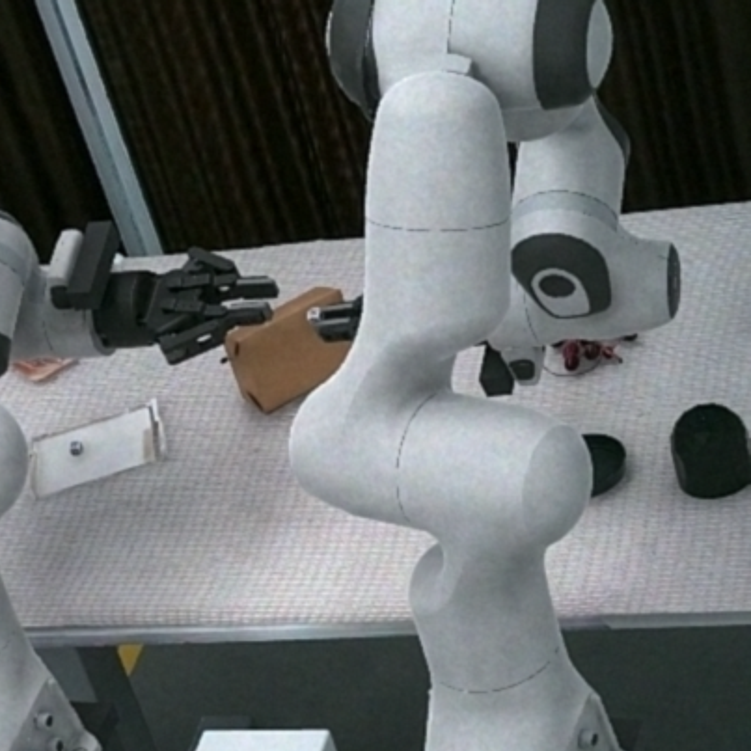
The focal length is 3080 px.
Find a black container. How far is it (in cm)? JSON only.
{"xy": [716, 459], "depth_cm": 277.8}
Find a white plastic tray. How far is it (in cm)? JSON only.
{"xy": [105, 448], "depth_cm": 314.9}
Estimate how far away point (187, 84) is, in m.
3.561
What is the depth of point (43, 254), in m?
3.714
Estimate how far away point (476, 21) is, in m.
2.313
